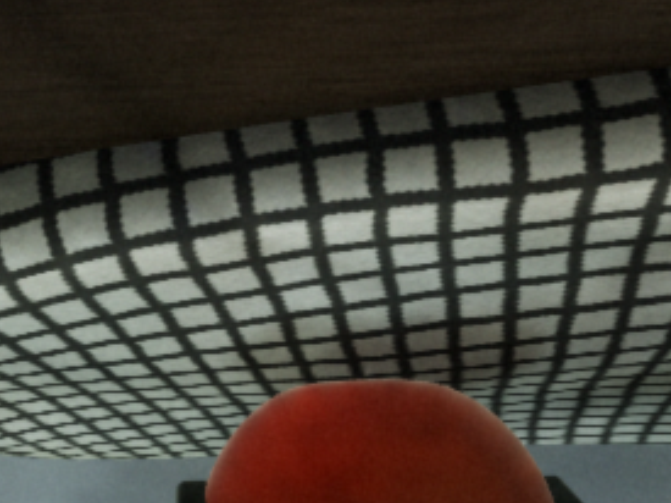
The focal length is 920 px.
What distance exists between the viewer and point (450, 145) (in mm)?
128

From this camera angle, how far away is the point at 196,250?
13.8cm

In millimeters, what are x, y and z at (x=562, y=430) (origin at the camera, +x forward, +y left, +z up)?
(249, -59, -48)

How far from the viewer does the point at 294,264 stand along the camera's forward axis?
14.7 cm

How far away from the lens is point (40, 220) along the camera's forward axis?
0.428 ft

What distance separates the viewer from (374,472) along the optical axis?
131mm

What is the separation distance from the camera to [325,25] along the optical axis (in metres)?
0.115

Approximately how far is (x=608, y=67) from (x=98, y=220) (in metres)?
0.070

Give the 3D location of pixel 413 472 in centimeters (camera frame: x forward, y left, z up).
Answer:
(13.1, -1.1, -3.2)

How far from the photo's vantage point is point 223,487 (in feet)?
0.462

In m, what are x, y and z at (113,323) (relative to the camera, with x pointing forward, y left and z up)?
(0.158, 0.039, -0.013)

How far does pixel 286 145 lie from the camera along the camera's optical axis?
0.129m

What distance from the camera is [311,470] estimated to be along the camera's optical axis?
0.133 metres
